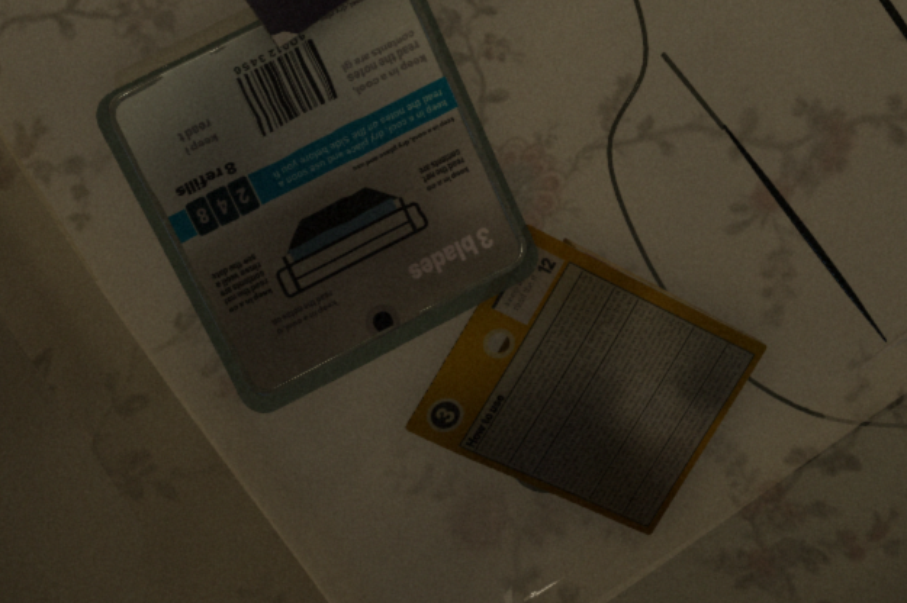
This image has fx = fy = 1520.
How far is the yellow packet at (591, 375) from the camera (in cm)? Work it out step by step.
Real span ≈ 7.9 cm
Edges: (534, 485), (643, 278)
Span in pixels = √((643 − 534)² + (485 − 278)²) = 234 px
Depth = focal length × real span / span in pixels = 1520 × 7.9 / 234 = 51.3 cm
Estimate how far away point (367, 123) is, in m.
0.45
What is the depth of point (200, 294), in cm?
45.3
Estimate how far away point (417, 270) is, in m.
0.47
